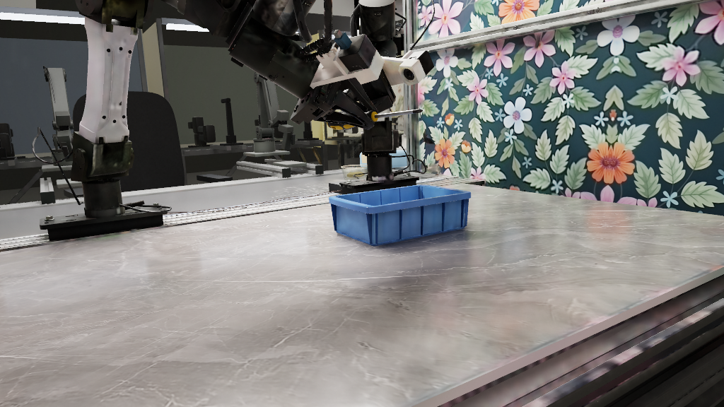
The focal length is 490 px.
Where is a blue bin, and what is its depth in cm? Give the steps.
Position in the image: (440, 208)
Endpoints: (333, 223), (468, 206)
Apparent size = √((468 − 333)² + (223 − 206)²) = 136 px
Actual size ≈ 22.0 cm
Depth = focal length × actual size / apparent size = 490 × 22.0 / 136 = 79.3 cm
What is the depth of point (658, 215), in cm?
83.3
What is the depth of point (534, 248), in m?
0.660
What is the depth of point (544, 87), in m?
1.163
